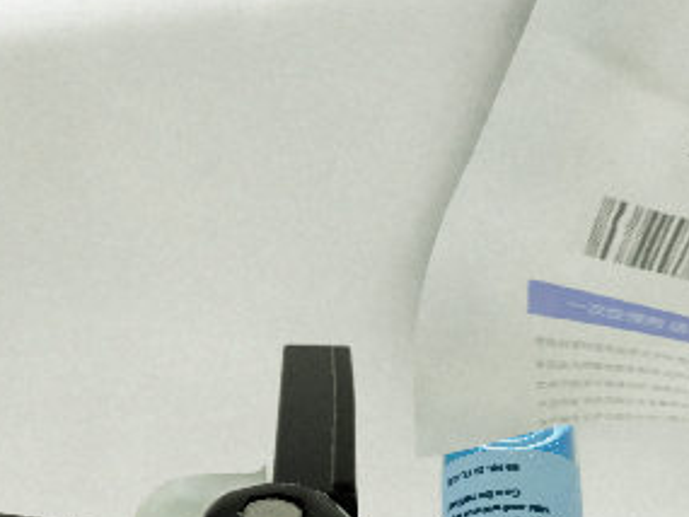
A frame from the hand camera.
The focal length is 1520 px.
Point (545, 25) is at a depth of 8.6 inches.
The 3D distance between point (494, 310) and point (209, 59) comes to 3.2 inches.
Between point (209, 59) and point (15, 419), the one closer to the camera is point (209, 59).
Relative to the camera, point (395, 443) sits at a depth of 14.0 inches.
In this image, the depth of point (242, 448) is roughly 14.2 inches.
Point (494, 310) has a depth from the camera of 11.3 inches.
